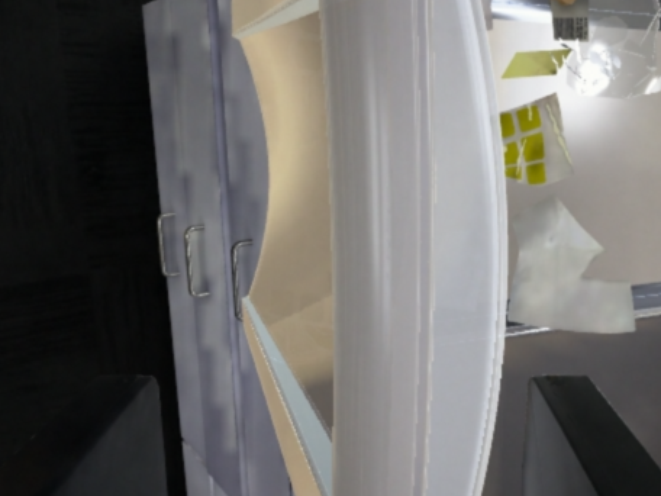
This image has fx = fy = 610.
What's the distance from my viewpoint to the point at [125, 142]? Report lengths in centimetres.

The point at [125, 142] sits about 114.4 centimetres away.

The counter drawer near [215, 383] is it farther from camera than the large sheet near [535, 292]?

Yep

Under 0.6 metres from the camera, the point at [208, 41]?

Nope

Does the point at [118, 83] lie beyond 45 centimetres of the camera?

Yep

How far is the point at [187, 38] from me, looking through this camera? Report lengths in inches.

Estimated at 33.7 inches.

